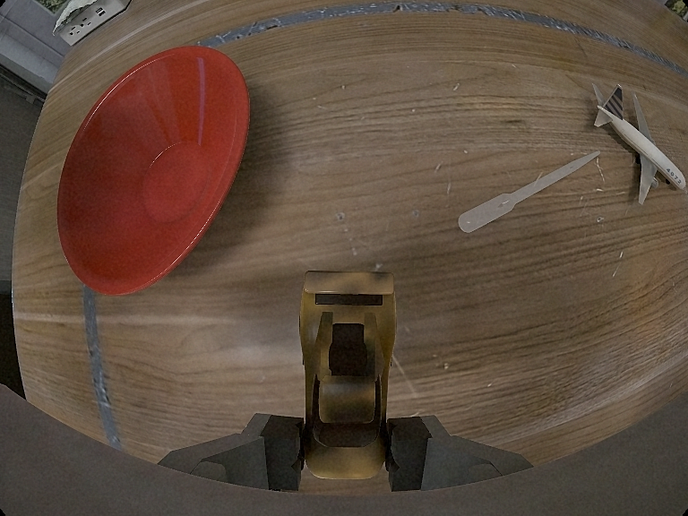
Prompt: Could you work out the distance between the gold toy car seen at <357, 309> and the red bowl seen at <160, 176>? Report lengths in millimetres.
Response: I'd say 195 mm.

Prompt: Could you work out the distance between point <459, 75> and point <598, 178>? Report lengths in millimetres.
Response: I'd say 137 mm.

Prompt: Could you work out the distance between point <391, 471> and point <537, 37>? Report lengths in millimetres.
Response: I'd say 338 mm.

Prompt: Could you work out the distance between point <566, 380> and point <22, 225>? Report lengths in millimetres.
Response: I'd say 589 mm.

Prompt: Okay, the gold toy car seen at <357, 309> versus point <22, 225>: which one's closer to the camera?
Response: Going with the gold toy car seen at <357, 309>.

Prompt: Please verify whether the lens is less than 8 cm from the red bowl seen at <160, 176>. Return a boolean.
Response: False

